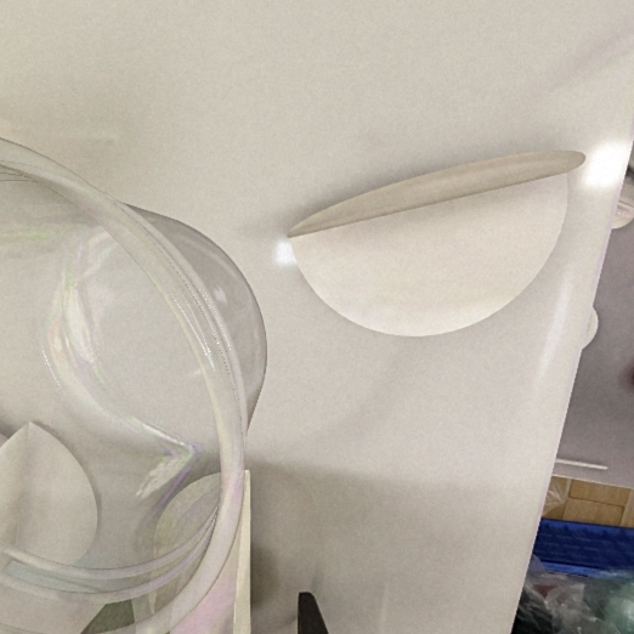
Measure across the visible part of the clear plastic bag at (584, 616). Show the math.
Real size ≈ 10.6 cm
Edges: (564, 629), (600, 607)
Size in the image = √((600 − 564)² + (629 − 607)²) = 42 px
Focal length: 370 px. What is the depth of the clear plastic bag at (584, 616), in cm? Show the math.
Depth = focal length × real size ÷ size in the image = 370 × 10.6 ÷ 42 = 93.4 cm
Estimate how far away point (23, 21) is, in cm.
8.2
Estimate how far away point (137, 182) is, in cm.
8.5
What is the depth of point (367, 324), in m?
0.079
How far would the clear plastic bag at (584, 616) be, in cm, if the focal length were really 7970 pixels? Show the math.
Depth = focal length × real size ÷ size in the image = 7970 × 10.6 ÷ 42 = 2011.5 cm
